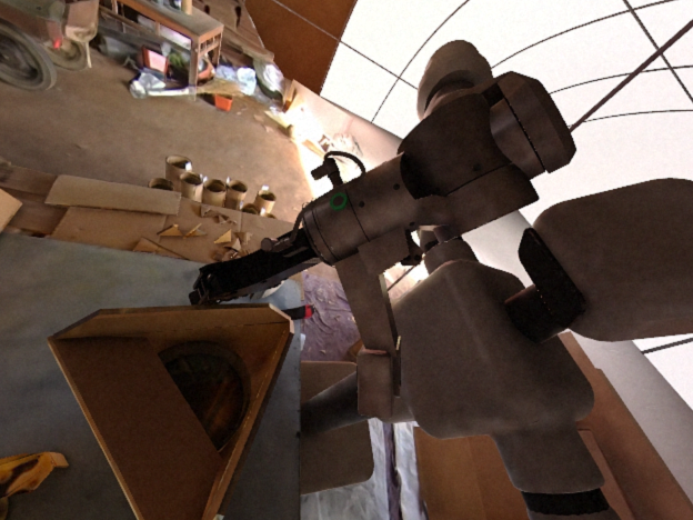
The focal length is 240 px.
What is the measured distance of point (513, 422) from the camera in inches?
11.58

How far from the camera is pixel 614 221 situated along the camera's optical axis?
234mm

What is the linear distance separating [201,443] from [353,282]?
19.5 centimetres

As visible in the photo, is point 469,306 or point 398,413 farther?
point 398,413

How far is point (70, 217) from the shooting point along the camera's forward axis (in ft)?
2.071

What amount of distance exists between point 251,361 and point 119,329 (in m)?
0.225

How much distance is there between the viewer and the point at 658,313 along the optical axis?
203mm

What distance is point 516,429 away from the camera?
301mm

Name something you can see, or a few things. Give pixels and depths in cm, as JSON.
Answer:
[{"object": "narrow cardboard strip", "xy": [111, 197], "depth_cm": 70.5}, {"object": "flat cardboard sheets", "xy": [120, 226], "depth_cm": 67.1}, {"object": "brown cardboard box", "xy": [176, 468], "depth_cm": 19.1}]

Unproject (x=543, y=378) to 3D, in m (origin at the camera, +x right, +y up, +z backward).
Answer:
(0.248, -0.149, -0.303)

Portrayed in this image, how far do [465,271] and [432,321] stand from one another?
10.1 centimetres

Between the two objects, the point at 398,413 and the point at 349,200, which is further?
the point at 398,413

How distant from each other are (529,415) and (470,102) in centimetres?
34.1

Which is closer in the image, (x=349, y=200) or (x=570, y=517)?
(x=349, y=200)

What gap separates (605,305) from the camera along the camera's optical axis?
218mm

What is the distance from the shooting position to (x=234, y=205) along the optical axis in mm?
1560

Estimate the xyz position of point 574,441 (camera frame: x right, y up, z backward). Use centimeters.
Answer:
(27.4, -21.8, -28.9)

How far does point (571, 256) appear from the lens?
9.59 inches
